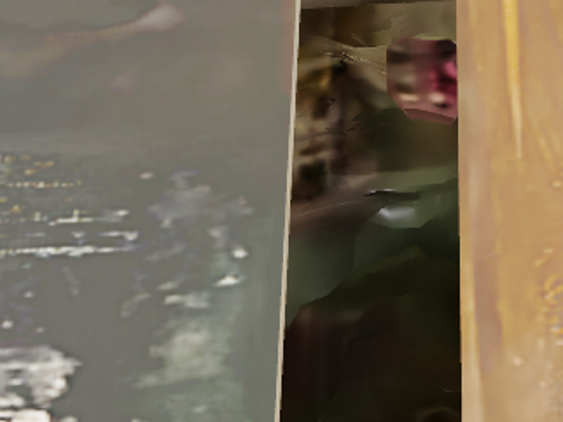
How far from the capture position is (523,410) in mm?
2403

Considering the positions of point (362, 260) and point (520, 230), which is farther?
point (362, 260)

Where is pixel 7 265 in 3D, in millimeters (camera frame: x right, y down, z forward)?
(-155, 31, 2529)

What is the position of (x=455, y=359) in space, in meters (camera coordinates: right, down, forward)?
(0.117, 0.100, 3.020)

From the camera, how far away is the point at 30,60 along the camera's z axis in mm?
2663

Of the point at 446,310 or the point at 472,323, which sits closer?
the point at 472,323

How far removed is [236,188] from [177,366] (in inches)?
5.83

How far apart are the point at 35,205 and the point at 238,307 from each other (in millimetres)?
152

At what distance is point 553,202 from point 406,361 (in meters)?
0.51

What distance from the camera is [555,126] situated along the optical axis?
8.441 ft

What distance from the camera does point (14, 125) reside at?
2619 mm

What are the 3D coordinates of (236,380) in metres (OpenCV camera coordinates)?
(-0.024, 0.093, 2.441)

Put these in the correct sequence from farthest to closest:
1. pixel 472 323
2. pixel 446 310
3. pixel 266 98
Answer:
pixel 446 310 → pixel 266 98 → pixel 472 323

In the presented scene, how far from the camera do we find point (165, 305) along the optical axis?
249.2 cm

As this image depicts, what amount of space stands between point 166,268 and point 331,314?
0.58 m

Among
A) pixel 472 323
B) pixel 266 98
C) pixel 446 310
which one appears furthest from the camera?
pixel 446 310

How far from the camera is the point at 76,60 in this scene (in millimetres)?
2659

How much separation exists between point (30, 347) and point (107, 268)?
0.07 meters

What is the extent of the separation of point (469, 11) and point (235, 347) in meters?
0.31

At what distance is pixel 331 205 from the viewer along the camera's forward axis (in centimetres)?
308.7

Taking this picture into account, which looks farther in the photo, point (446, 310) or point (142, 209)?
point (446, 310)

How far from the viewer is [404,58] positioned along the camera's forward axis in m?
3.11

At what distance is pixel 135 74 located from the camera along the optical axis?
104.10 inches
